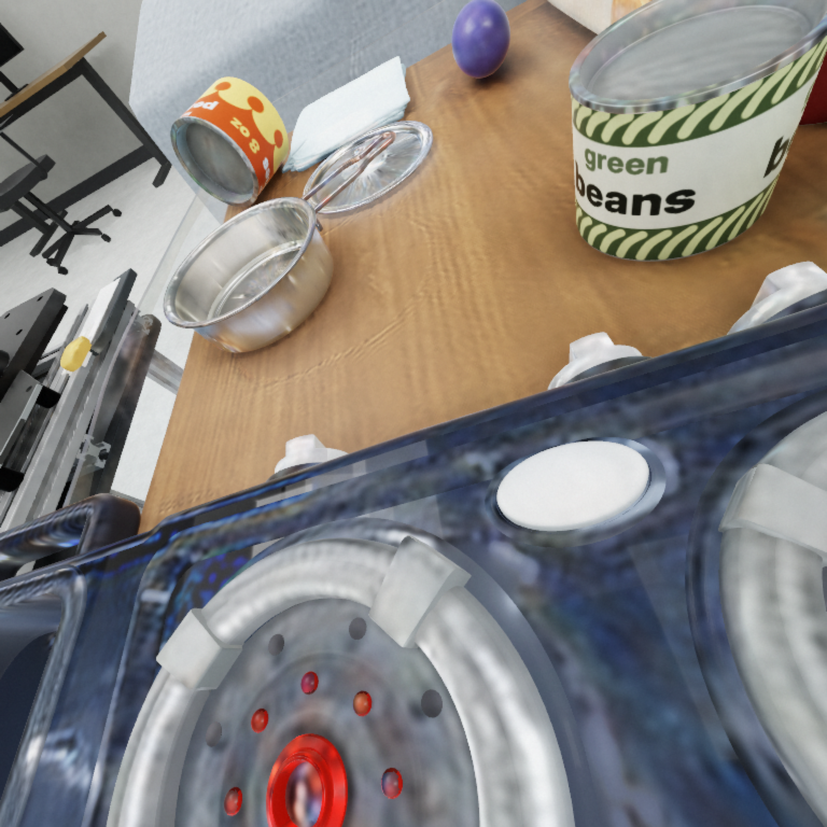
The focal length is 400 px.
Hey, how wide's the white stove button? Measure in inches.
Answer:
0.7 inches.
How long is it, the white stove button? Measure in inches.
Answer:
1.1 inches.
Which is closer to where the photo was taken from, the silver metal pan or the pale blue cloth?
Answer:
The silver metal pan.
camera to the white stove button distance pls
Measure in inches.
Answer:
3.0 inches.
